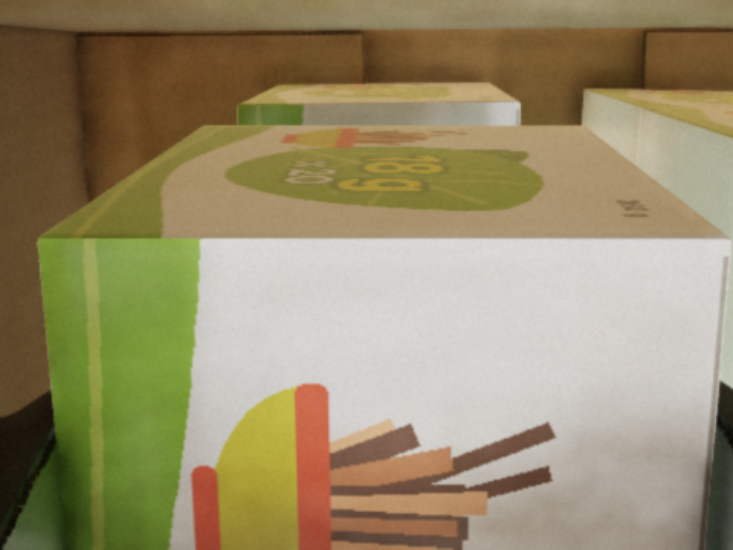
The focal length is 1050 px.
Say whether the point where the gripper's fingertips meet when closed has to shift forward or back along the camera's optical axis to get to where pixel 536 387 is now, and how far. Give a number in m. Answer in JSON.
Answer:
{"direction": "back", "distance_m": 0.039}

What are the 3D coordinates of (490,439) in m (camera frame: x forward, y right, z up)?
(0.112, 0.013, -0.018)

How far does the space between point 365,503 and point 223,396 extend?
2.0 centimetres

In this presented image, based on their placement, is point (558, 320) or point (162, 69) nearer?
point (558, 320)

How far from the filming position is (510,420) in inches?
4.39

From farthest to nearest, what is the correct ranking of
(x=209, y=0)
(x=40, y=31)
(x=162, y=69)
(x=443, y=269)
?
(x=162, y=69) > (x=40, y=31) > (x=209, y=0) > (x=443, y=269)

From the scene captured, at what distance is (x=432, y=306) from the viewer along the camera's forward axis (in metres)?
0.11

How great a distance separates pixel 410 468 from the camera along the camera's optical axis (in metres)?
0.11

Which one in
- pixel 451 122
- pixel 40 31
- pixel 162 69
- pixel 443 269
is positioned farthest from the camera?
pixel 162 69

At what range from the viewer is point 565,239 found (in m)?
0.11

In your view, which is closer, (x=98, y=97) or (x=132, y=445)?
(x=132, y=445)

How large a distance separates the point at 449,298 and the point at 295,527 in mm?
31

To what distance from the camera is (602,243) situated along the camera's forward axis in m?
0.11

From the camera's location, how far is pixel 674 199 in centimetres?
12.5

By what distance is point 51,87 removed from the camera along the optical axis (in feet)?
1.07

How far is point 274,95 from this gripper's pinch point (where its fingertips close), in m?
0.16

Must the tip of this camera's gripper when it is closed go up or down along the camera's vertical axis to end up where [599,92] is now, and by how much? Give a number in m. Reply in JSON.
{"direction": "up", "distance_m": 0.068}

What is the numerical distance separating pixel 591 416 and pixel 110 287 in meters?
0.05

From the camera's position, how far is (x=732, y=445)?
0.365 ft

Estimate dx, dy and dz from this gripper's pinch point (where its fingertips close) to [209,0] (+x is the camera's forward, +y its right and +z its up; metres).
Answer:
(0.022, -0.030, 0.055)

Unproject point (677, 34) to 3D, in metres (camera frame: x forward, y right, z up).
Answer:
(0.343, 0.103, 0.080)

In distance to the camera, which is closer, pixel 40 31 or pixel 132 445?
pixel 132 445

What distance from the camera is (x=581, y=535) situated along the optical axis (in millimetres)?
115

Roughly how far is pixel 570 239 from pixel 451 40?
0.836ft

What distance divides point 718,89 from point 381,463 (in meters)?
0.27

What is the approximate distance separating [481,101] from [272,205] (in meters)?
0.15

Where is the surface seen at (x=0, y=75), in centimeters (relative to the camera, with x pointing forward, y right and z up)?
(28.7, -9.9, 5.4)
